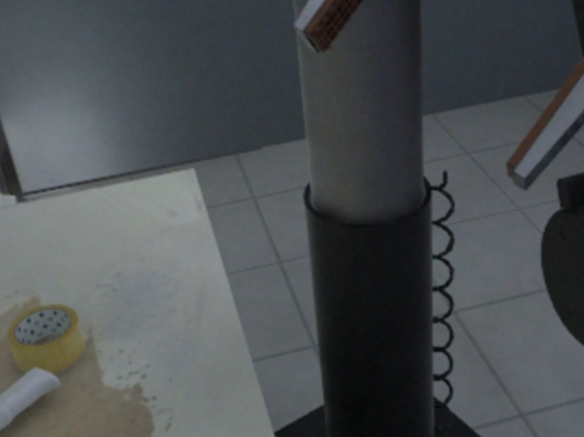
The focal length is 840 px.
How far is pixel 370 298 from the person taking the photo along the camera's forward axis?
1.032 meters

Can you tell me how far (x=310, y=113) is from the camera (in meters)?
0.944

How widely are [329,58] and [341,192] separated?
0.167m

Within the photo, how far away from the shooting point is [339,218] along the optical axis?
39.07 inches

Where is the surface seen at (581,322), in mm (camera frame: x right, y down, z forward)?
(145, 52, 423)

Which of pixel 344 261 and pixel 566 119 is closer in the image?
pixel 566 119

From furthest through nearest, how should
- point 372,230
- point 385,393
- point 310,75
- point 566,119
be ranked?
point 385,393
point 372,230
point 310,75
point 566,119

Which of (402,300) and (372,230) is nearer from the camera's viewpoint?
(372,230)

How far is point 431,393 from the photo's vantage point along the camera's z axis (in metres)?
1.188

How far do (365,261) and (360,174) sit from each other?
11.5 cm

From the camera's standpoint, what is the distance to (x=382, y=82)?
0.887 meters

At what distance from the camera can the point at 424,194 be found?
3.381ft

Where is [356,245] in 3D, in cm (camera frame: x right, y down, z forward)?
(7.6, 3.2, 99.1)

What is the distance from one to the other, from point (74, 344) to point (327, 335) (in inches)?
13.95

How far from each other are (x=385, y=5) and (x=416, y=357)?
1.587 ft

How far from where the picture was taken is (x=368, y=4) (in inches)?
32.98

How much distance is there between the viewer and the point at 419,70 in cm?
92.3

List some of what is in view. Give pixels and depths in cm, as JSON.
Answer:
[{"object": "yellow tape roll", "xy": [46, 323], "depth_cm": 122.6}]
